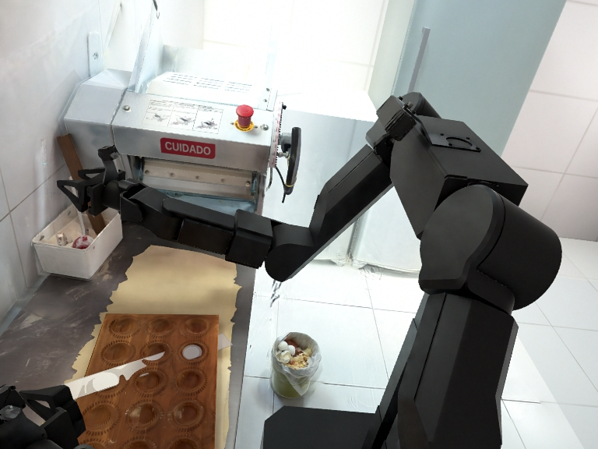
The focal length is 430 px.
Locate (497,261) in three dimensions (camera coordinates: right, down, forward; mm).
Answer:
(210, 39, 458)

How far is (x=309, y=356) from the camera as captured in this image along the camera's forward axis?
1.810m

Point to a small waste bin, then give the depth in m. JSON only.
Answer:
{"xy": [294, 381], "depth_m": 1.696}

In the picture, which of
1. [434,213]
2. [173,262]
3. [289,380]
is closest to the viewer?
[434,213]

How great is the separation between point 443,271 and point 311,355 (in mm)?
1411

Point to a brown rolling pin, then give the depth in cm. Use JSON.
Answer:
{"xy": [72, 167], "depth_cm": 99.5}

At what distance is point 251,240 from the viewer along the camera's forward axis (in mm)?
883

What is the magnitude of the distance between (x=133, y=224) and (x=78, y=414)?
73.0 centimetres

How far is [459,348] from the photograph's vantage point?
44.4cm

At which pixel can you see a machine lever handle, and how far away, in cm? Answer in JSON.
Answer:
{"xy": [290, 141], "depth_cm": 105.7}

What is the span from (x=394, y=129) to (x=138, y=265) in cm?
71.1

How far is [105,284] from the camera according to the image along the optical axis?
96.4 cm

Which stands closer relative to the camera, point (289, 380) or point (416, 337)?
point (416, 337)

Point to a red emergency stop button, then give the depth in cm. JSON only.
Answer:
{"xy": [242, 119], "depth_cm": 99.8}

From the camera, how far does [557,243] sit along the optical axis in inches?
19.21

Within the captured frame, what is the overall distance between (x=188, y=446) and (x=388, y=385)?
21.46 inches

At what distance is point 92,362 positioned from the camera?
29.96 inches

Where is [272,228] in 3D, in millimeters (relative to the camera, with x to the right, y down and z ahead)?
(-58, 8, 968)

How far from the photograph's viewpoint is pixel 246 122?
3.301 feet

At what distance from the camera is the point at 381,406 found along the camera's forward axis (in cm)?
107.8

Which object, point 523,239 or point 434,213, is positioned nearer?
point 523,239
